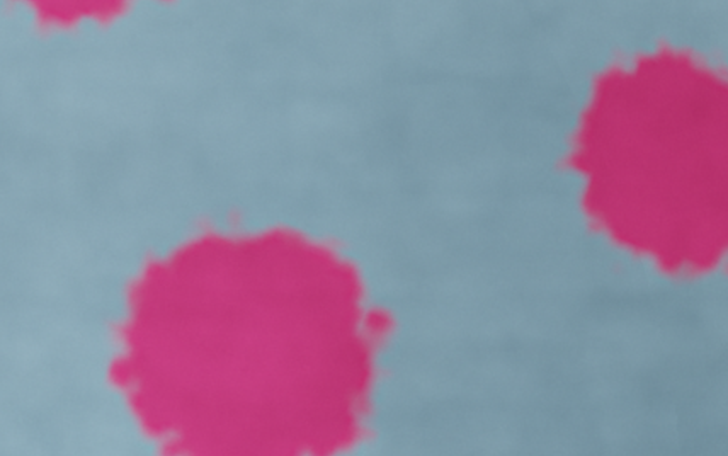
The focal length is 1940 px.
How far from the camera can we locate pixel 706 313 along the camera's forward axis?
76 mm

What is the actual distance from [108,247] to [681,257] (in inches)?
0.87

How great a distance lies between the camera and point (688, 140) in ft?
0.250

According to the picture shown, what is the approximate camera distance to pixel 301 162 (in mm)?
75

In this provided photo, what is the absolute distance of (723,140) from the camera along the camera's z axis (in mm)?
77

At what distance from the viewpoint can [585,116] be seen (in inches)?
2.96

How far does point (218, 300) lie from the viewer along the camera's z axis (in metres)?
0.075

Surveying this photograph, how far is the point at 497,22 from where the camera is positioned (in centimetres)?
7.6

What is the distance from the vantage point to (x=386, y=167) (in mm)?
74

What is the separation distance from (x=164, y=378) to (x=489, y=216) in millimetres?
14

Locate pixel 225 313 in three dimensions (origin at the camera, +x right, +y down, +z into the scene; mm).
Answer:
(-5, 3, 75)

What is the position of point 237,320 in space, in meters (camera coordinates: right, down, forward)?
(-0.005, 0.004, 0.074)

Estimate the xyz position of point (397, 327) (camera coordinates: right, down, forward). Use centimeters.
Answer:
(0.1, 0.4, 7.4)

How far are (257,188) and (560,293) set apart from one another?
0.040ft

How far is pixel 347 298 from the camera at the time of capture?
0.074 m
